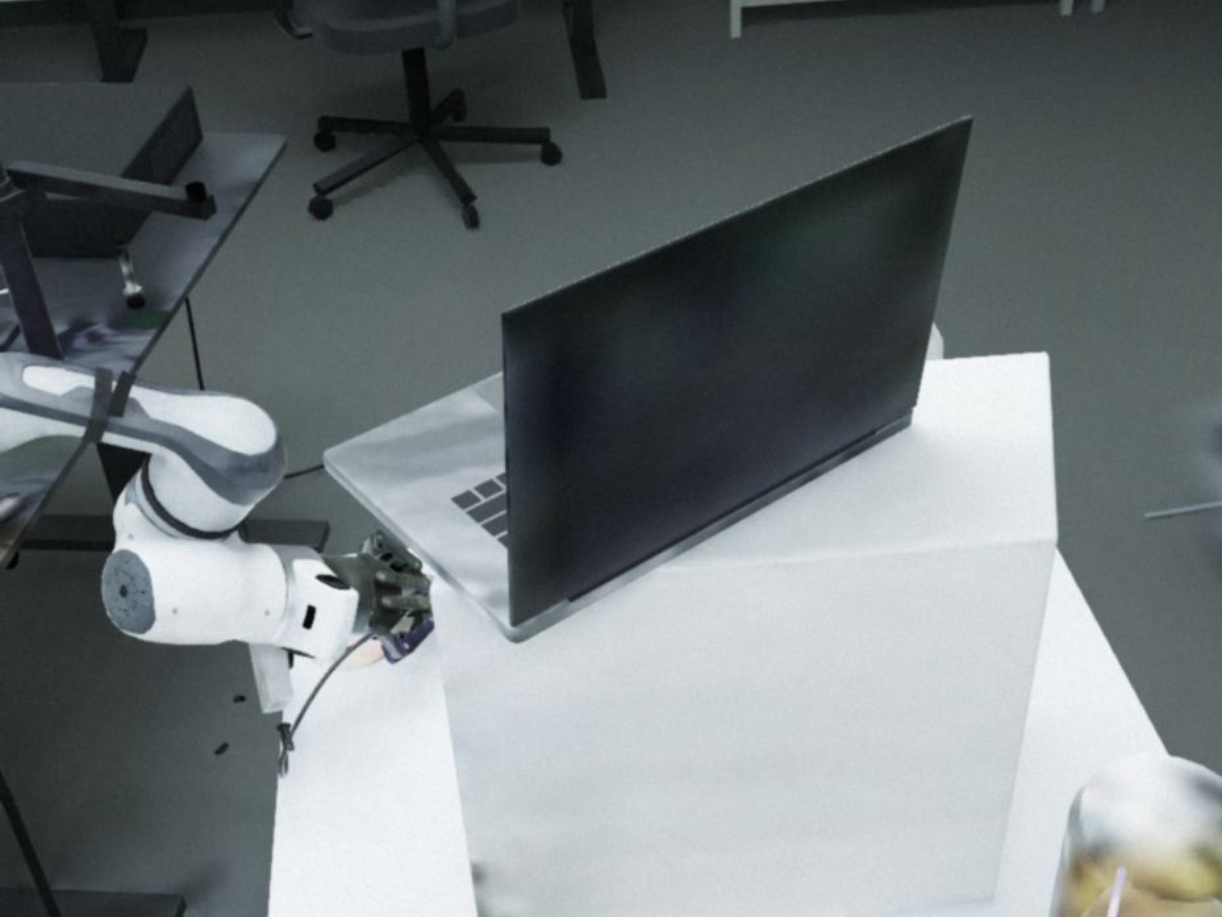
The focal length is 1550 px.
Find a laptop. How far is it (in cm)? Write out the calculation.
Pixel: (805, 379)
Edge pixels: (401, 539), (950, 232)
Size in the image = √((950 - 401)² + (539 - 232)²) = 629 px
Real size ≈ 42.9 cm
Distance from the camera = focal length · real size / size in the image = 1550 · 42.9 / 629 = 105.7 cm
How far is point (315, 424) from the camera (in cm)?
299.8
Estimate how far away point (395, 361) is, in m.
3.173
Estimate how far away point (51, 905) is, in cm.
173.5
